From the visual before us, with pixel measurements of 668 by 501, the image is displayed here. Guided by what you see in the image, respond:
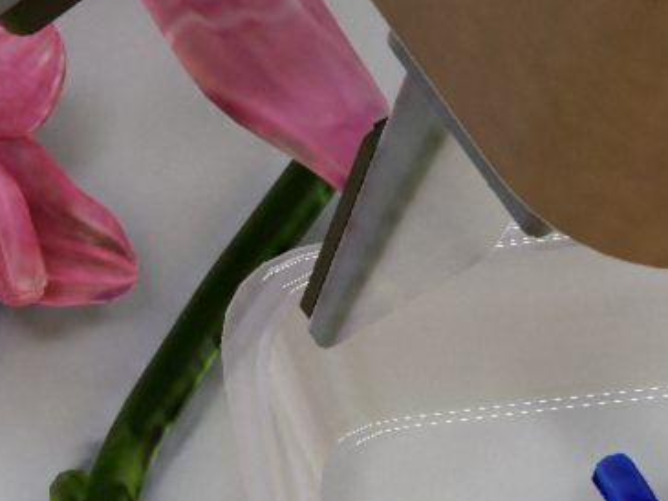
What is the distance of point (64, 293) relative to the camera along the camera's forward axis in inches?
26.87

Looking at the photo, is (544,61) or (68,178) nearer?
(544,61)

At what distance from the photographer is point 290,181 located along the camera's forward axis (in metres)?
0.704

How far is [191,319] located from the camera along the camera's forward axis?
2.283 feet

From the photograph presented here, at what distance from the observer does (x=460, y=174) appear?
0.500m

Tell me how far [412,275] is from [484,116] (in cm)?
9.8

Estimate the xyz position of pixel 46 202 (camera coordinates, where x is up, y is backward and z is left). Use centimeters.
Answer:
(0.7, -67.9, 4.3)

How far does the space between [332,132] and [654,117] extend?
139 millimetres

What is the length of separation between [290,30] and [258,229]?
14.7cm

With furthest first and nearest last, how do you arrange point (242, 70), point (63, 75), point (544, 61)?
1. point (63, 75)
2. point (242, 70)
3. point (544, 61)

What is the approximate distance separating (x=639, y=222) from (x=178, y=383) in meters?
0.267

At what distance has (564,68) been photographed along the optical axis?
41.5 cm

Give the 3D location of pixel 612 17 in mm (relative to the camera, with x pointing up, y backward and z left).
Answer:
(21, -401, -25)

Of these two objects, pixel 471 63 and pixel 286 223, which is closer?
pixel 471 63

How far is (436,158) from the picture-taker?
48.6 centimetres

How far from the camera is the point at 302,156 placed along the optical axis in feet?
1.786

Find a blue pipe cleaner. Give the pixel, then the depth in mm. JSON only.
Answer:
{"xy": [614, 481], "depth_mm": 677}

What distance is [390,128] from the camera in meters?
0.489
